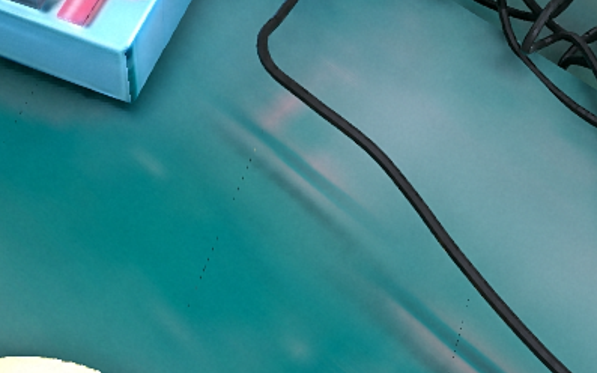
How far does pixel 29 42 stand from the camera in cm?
24.5

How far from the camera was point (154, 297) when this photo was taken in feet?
0.756

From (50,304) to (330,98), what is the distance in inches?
4.07

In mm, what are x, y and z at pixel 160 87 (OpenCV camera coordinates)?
(-42, -30, 264)

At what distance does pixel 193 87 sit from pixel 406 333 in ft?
0.317

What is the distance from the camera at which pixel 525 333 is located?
7.13 inches

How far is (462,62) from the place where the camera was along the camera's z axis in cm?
28.0

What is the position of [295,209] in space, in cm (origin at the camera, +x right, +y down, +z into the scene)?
(-0.1, 0.7, 24.8)

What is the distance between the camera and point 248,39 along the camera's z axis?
27.7 cm

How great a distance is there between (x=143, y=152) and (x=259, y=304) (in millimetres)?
57

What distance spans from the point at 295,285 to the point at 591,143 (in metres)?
0.100

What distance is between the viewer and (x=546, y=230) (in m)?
0.253

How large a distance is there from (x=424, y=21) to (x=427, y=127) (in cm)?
4.0

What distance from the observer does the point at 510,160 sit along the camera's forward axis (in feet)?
0.865

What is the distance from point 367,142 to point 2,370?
0.335 feet

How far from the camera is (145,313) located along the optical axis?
8.98 inches

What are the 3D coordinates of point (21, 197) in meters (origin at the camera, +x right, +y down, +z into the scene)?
(-0.078, 0.003, 0.241)

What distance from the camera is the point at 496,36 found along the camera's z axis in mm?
286
